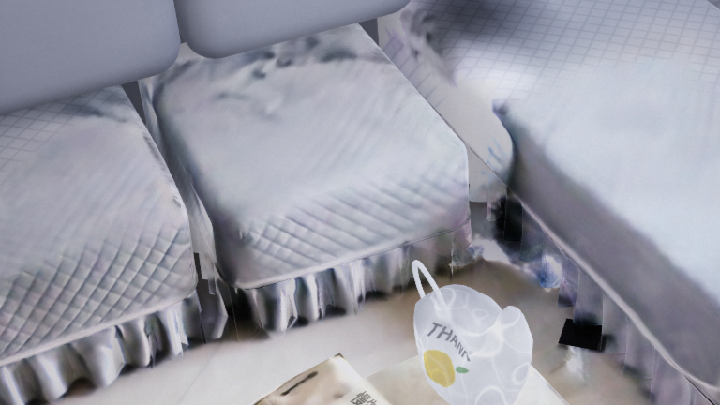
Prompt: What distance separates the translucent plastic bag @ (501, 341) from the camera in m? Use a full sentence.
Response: The translucent plastic bag @ (501, 341) is at a depth of 2.2 metres.

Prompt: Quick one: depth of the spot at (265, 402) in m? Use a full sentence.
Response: The spot at (265, 402) sits 2.3 metres from the camera.

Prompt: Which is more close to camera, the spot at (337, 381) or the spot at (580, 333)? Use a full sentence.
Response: The nearer to the camera, of the spot at (337, 381) and the spot at (580, 333), is the spot at (337, 381).

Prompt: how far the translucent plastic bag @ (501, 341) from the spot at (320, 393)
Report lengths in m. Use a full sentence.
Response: distance from the translucent plastic bag @ (501, 341) to the spot at (320, 393) is roughly 0.3 metres

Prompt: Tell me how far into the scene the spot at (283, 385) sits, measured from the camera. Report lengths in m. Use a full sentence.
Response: Measured from the camera, the spot at (283, 385) is 2.3 metres away.

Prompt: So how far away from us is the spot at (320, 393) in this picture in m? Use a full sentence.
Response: The depth of the spot at (320, 393) is 2.3 metres.

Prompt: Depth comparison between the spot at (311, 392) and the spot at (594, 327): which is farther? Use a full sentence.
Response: Of the spot at (311, 392) and the spot at (594, 327), the one with the larger depth is the spot at (594, 327).

